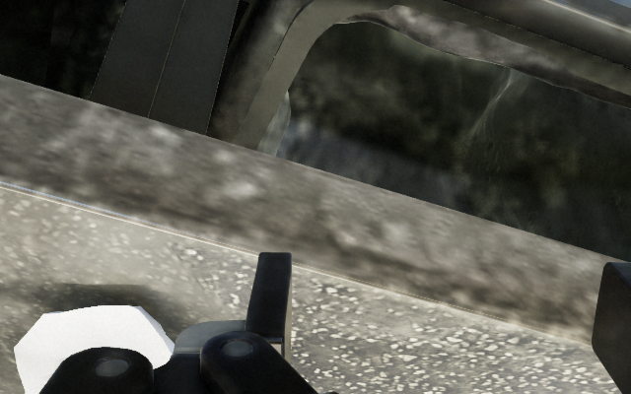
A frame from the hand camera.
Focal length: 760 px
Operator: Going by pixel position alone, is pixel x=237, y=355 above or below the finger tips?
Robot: Below
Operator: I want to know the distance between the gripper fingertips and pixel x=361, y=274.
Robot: About 0.033 m
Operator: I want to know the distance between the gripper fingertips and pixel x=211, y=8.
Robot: About 0.167 m
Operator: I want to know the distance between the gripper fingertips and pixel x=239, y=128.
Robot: About 0.299 m
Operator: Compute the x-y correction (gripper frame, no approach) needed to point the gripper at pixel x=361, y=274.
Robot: Left 0.016 m; down 0.010 m
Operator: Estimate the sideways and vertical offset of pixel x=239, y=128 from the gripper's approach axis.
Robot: Left 0.074 m; down 0.038 m
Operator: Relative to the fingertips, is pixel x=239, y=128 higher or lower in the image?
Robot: Higher
